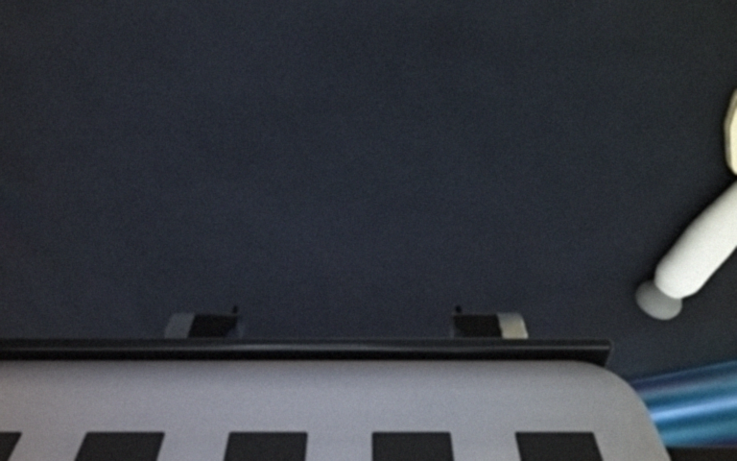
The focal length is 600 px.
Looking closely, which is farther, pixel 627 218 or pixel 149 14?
pixel 627 218

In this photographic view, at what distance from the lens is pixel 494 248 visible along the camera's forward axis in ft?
1.01

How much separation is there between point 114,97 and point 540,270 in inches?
8.80

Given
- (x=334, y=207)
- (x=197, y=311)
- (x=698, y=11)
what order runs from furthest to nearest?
(x=197, y=311), (x=334, y=207), (x=698, y=11)

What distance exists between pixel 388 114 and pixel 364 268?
0.09 m

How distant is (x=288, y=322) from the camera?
1.125 feet

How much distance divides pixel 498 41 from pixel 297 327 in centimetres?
19.1

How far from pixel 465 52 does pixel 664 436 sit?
1.019 feet

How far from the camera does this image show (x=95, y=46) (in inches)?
9.73

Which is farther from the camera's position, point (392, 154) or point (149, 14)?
point (392, 154)

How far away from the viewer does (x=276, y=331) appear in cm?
34.8

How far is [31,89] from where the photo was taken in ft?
0.85

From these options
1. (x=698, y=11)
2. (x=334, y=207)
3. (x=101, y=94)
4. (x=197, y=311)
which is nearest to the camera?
(x=698, y=11)

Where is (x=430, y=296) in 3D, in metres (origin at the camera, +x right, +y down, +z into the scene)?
(0.034, 0.036, 0.329)

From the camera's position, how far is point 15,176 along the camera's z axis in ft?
0.94

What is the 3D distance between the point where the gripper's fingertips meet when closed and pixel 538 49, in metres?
0.16

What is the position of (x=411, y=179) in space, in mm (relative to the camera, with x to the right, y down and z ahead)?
(20, -24, 284)

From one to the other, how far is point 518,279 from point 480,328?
0.20 meters

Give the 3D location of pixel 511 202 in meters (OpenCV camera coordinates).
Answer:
(0.069, -0.014, 0.291)

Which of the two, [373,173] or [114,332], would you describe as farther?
[114,332]

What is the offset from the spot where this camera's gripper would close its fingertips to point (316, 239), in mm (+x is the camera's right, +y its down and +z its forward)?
(-22, -18, 171)

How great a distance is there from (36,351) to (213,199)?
23.0 centimetres

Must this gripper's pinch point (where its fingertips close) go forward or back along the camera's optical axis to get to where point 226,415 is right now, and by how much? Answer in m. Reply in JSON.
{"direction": "back", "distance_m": 0.078}

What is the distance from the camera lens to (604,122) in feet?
0.87

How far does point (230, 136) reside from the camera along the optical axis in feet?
0.89

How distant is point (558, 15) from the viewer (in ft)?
0.78

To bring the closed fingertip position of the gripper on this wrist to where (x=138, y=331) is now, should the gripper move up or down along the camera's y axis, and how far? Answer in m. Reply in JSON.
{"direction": "down", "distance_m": 0.036}
